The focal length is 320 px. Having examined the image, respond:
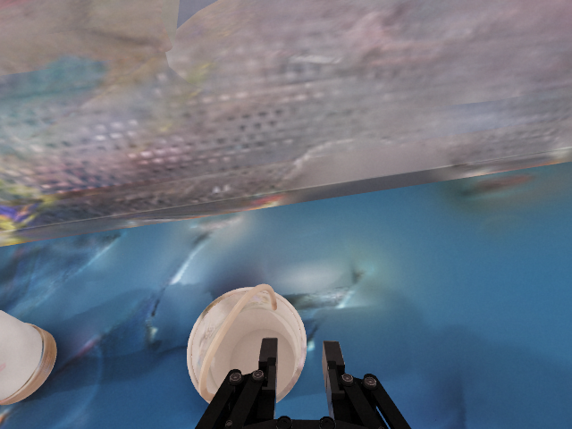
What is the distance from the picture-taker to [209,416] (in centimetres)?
12.2

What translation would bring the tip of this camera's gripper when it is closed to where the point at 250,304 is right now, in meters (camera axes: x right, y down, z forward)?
(-0.031, -0.015, 0.034)

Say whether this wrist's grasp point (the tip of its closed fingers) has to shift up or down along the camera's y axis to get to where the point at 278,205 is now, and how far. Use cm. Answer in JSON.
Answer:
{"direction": "up", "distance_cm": 8.2}

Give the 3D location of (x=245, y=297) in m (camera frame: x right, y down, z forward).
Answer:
(-0.018, 0.038, 0.145)

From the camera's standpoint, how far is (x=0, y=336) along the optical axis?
0.198 m

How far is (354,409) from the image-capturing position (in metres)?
0.129

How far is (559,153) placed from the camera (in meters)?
0.299

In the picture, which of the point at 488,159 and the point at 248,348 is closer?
the point at 248,348

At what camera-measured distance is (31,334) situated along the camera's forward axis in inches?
9.03

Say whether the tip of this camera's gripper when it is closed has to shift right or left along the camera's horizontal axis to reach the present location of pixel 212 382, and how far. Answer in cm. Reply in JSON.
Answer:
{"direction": "left", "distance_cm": 5.1}

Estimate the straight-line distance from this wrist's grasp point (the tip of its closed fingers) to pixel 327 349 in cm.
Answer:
1.8

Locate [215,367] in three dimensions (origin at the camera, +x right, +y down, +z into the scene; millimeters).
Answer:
(-45, 98, 205)

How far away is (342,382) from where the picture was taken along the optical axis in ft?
0.461

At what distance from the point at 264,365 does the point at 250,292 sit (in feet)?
0.118

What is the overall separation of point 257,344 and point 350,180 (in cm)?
16.1

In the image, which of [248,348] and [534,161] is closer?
[248,348]

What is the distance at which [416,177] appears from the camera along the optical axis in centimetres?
30.1

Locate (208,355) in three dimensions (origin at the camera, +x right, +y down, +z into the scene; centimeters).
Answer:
(-3.2, 5.8, 13.2)

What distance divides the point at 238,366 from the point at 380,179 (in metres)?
0.199

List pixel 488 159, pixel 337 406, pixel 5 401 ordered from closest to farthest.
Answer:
pixel 337 406 → pixel 5 401 → pixel 488 159

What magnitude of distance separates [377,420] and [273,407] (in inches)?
1.62

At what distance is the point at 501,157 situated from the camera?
294 millimetres

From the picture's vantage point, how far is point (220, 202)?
0.964 feet

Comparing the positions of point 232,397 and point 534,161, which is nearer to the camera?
point 232,397

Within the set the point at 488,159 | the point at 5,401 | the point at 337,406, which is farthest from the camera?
the point at 488,159

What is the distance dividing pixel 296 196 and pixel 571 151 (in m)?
0.261
